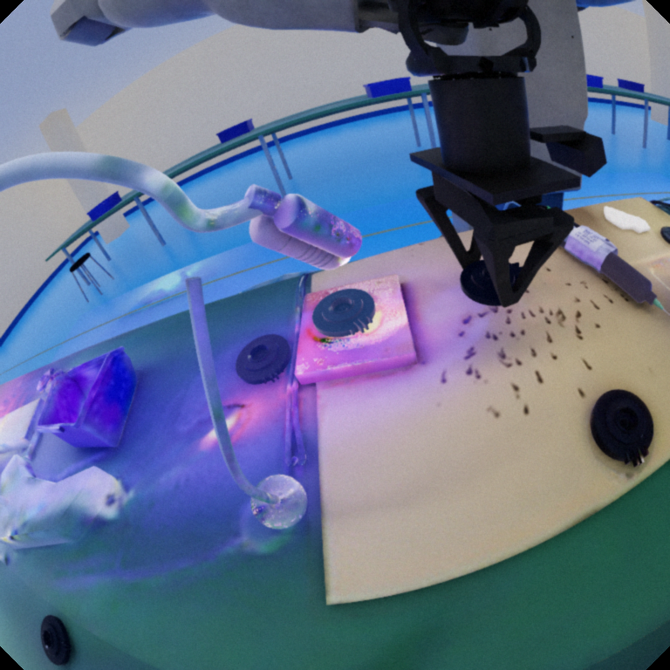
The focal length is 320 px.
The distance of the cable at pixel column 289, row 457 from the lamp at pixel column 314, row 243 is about 134 mm.
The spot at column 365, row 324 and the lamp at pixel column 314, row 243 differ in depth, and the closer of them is the lamp at pixel column 314, row 243.
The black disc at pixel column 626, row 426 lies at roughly 133 mm from the camera.
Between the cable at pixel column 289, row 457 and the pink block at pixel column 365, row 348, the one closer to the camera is the cable.
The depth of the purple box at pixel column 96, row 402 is 244 mm.
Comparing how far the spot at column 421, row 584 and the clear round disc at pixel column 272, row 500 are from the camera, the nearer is the spot at column 421, row 584.
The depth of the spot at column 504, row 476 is 152 mm.
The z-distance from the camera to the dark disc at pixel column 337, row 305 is 270 mm.
